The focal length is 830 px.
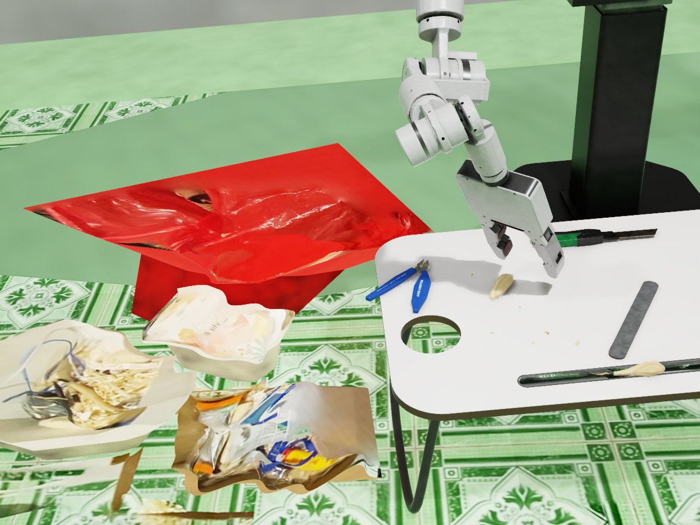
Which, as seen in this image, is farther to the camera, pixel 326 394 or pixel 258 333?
pixel 258 333

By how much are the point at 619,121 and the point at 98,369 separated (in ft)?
4.506

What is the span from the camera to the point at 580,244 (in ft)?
5.876

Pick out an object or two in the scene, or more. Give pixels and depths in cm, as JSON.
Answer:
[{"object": "blue handled cutters", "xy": [424, 278], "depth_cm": 172.1}, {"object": "utility knife", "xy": [585, 236], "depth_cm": 178.9}, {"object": "brown cardboard box", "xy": [281, 446], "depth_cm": 179.2}, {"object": "white packaging", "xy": [237, 355], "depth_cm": 197.2}, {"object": "dark grey flat strip", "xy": [641, 302], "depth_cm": 161.8}, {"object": "red plastic bag", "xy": [241, 234], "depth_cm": 205.1}]

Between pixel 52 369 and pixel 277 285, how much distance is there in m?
0.587

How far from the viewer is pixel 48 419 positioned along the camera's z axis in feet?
5.915

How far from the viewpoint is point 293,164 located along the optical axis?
7.529 ft

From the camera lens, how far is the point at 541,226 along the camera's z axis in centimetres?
145.3

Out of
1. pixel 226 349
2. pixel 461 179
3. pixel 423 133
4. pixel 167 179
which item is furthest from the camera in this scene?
pixel 167 179

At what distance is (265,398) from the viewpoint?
1.887 meters

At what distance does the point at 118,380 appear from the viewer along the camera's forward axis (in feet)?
6.515

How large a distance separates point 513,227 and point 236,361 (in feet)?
2.682

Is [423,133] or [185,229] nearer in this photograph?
[423,133]

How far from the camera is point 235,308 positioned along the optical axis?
2.126 meters

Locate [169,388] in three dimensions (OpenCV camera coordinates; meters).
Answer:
(-0.416, 0.290, 1.907)

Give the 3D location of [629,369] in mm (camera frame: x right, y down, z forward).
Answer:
(493, 189, 1456)

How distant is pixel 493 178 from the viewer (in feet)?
4.579

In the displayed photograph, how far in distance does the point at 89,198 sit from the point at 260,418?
0.810 m
